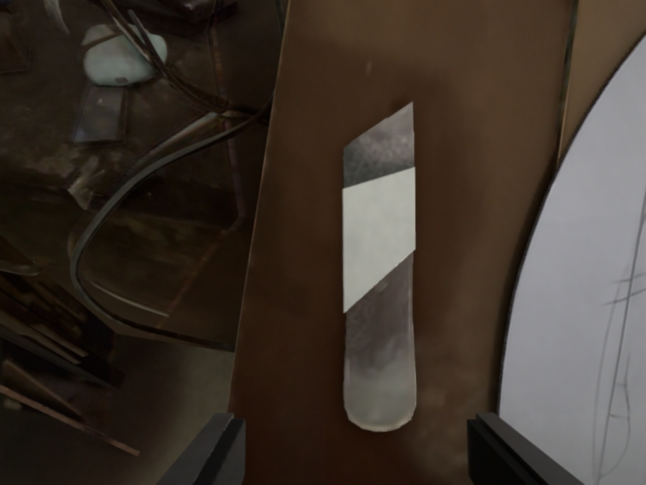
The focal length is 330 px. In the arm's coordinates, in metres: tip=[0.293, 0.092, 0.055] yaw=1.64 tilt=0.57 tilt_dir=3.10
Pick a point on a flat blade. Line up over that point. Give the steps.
Flat blade: at (374, 352)
Spot straight below the gripper: (323, 465)
Error right in the image ≈ 0.020 m
Error up in the image ≈ 0.040 m
Image right, in the arm's axes = (cos(yaw), sin(yaw)) = (cos(1.64), sin(1.64)) = (-0.069, 0.998)
Image up, in the arm's axes = (-sin(yaw), cos(yaw)) = (-0.998, -0.069)
Move = error right × image right + error up × image up = 0.020 × (-0.069, 0.998) + 0.040 × (-0.998, -0.069) = (-0.041, 0.017) m
Goal = tip + move = (0.293, 0.092) + (-0.041, 0.017) = (0.252, 0.109) m
Length of the move = √((-0.041)² + 0.017²) = 0.044 m
Lined up to begin with (within 0.02 m)? 0.044 ≥ 0.02, so no
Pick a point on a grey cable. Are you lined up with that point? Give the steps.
Grey cable: at (94, 303)
Spot straight below the gripper: (323, 465)
Error right in the image ≈ -0.148 m
Error up in the image ≈ 0.087 m
Image right, in the arm's axes = (cos(yaw), sin(yaw)) = (cos(1.64), sin(1.64)) = (-0.069, 0.998)
Image up, in the arm's axes = (-sin(yaw), cos(yaw)) = (-0.998, -0.069)
Move = error right × image right + error up × image up = -0.148 × (-0.069, 0.998) + 0.087 × (-0.998, -0.069) = (-0.077, -0.154) m
Goal = tip + move = (0.293, 0.092) + (-0.077, -0.154) = (0.216, -0.062) m
Length of the move = √((-0.077)² + (-0.154)²) = 0.172 m
Lined up (within 0.02 m)? 0.172 ≥ 0.02, so no
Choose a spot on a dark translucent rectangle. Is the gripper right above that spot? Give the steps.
Dark translucent rectangle: at (95, 131)
Spot straight below the gripper: (323, 465)
Error right in the image ≈ -0.137 m
Error up in the image ≈ 0.158 m
Image right, in the arm's axes = (cos(yaw), sin(yaw)) = (cos(1.64), sin(1.64)) = (-0.069, 0.998)
Image up, in the arm's axes = (-sin(yaw), cos(yaw)) = (-0.998, -0.069)
Move = error right × image right + error up × image up = -0.137 × (-0.069, 0.998) + 0.158 × (-0.998, -0.069) = (-0.148, -0.148) m
Goal = tip + move = (0.293, 0.092) + (-0.148, -0.148) = (0.145, -0.056) m
Length of the move = √((-0.148)² + (-0.148)²) = 0.209 m
Lined up (within 0.02 m)? 0.209 ≥ 0.02, so no
